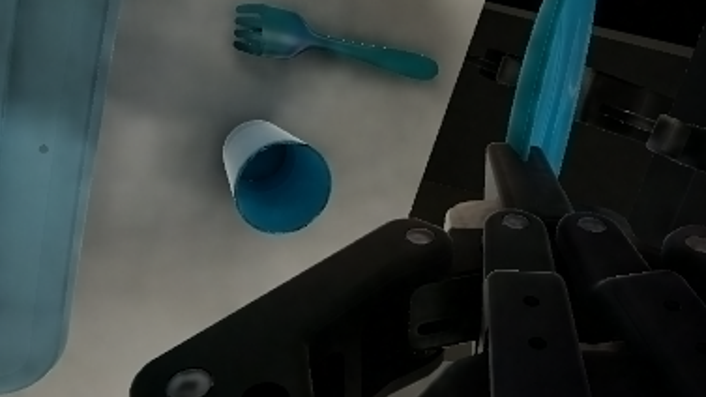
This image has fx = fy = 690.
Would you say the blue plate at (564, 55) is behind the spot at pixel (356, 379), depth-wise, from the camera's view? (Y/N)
Y
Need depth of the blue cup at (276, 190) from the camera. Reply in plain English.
Relative to the camera, the blue cup at (276, 190) sits at a depth of 33cm.
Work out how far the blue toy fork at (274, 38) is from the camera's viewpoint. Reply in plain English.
Looking through the camera, the blue toy fork at (274, 38) is about 31cm away.
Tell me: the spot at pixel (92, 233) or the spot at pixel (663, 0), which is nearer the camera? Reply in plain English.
In this photo, of the spot at pixel (92, 233) and the spot at pixel (663, 0), the one closer to the camera is the spot at pixel (92, 233).
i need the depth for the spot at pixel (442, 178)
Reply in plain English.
The spot at pixel (442, 178) has a depth from the camera of 93cm.
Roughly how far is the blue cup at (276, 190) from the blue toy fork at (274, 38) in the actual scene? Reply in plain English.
The Euclidean distance from the blue cup at (276, 190) to the blue toy fork at (274, 38) measures 7cm.
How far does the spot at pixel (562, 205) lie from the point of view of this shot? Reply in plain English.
The spot at pixel (562, 205) lies at roughly 14cm from the camera.
